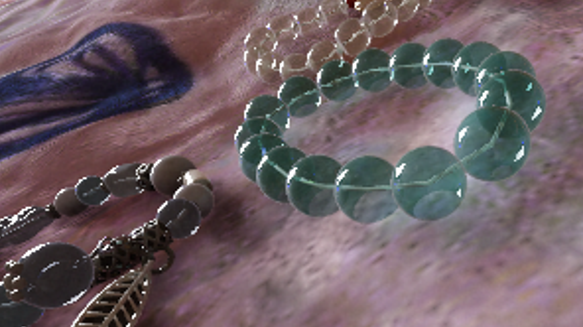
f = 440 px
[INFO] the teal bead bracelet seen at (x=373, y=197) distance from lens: 6.5 centimeters
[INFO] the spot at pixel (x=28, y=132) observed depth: 19.2 centimeters
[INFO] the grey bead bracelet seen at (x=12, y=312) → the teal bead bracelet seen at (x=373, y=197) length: 6.2 centimeters
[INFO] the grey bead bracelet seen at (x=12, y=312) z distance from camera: 8.3 centimeters
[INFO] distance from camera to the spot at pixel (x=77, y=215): 12.4 centimeters
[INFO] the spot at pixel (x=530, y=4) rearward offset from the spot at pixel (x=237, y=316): 4.4 centimeters
